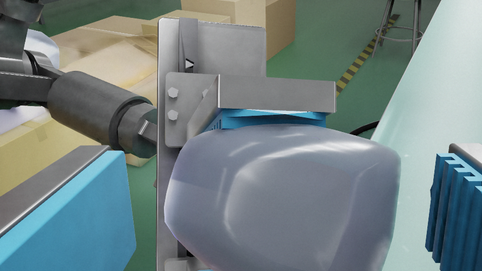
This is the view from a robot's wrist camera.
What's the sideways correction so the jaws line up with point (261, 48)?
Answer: left by 0.007 m
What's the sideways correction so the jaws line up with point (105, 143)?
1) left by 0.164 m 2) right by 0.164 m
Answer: 1
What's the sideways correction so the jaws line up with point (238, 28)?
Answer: left by 0.016 m
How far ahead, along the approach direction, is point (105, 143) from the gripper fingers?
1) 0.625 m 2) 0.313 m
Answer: 2
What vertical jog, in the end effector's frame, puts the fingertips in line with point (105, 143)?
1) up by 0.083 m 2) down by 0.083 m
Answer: 2
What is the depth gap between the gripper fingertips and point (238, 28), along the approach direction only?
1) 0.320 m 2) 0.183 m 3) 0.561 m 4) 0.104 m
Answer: 4
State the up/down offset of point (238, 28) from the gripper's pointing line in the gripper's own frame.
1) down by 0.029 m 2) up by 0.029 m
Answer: 2
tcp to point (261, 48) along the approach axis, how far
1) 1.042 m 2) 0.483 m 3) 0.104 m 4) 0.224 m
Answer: 3
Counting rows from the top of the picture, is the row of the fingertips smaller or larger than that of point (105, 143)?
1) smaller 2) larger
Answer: 2
